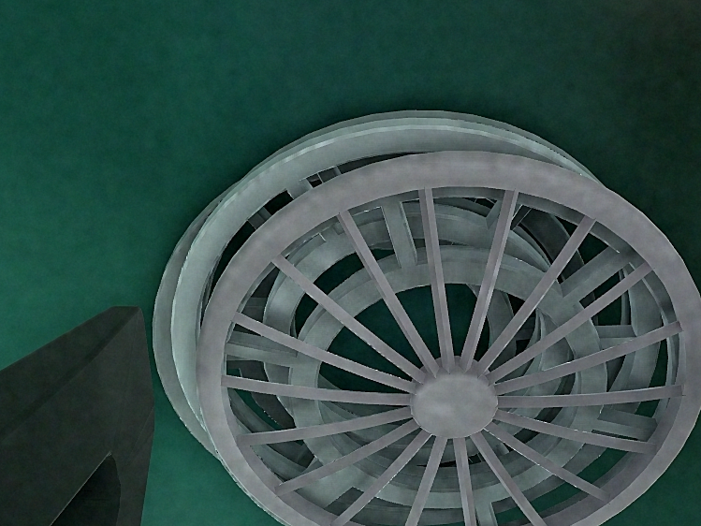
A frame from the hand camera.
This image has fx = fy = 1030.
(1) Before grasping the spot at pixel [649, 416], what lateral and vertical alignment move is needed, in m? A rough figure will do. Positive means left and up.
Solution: [-0.03, -0.03]
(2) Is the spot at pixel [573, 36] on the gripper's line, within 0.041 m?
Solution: yes
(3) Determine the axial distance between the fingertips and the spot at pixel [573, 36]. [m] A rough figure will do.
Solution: 0.02
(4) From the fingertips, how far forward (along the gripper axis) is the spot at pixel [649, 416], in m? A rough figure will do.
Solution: 0.02
